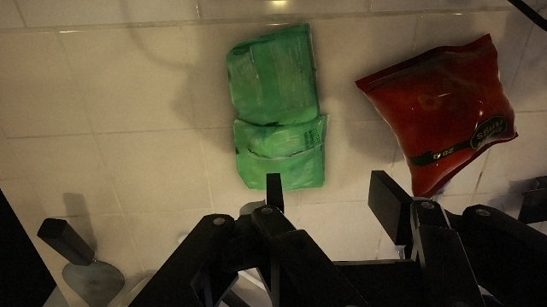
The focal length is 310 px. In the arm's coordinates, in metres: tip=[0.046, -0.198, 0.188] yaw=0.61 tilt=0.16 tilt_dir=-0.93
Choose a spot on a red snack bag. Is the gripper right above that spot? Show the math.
Red snack bag: pixel (429, 93)
Where the gripper would land: (296, 97)
Offset right in the image ≈ 0.110 m
Offset up in the image ≈ 0.014 m
Image right, in the arm's axes = (cos(yaw), sin(yaw)) = (cos(0.61), sin(0.61)) = (0.820, 0.573)
Image up, in the arm's axes = (-sin(yaw), cos(yaw)) = (-0.573, 0.820)
Move = offset right * image right + offset up * image up = 0.110 * (0.820, 0.573) + 0.014 * (-0.573, 0.820) = (0.082, 0.075) m
New position = tip + move = (0.046, -0.198) + (0.082, 0.075) = (0.128, -0.123) m
Length of the move = sqrt(0.082^2 + 0.075^2) = 0.111 m
Lined up (within 0.02 m)? 0.111 >= 0.02, so no
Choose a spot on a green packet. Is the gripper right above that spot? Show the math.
Green packet: pixel (294, 144)
Where the gripper would land: (296, 97)
Offset right in the image ≈ -0.002 m
Offset up in the image ≈ -0.050 m
Image right, in the arm's axes = (cos(yaw), sin(yaw)) = (cos(0.61), sin(0.61)) = (0.820, 0.573)
Image up, in the arm's axes = (-sin(yaw), cos(yaw)) = (-0.573, 0.820)
Move = offset right * image right + offset up * image up = -0.002 * (0.820, 0.573) + (-0.050) * (-0.573, 0.820) = (0.027, -0.042) m
New position = tip + move = (0.046, -0.198) + (0.027, -0.042) = (0.073, -0.240) m
Length of the move = sqrt(0.027^2 + (-0.042)^2) = 0.050 m
Lined up (within 0.02 m)? 0.050 >= 0.02, so no
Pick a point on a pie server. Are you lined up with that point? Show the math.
Pie server: pixel (85, 277)
Where the gripper would land: (296, 97)
Offset right in the image ≈ -0.294 m
Offset up in the image ≈ -0.264 m
Image right, in the arm's axes = (cos(yaw), sin(yaw)) = (cos(0.61), sin(0.61)) = (0.820, 0.573)
Image up, in the arm's axes = (-sin(yaw), cos(yaw)) = (-0.573, 0.820)
Move = offset right * image right + offset up * image up = -0.294 * (0.820, 0.573) + (-0.264) * (-0.573, 0.820) = (-0.090, -0.385) m
New position = tip + move = (0.046, -0.198) + (-0.090, -0.385) = (-0.044, -0.583) m
Length of the move = sqrt((-0.090)^2 + (-0.385)^2) = 0.395 m
Lined up (within 0.02 m)? 0.395 >= 0.02, so no
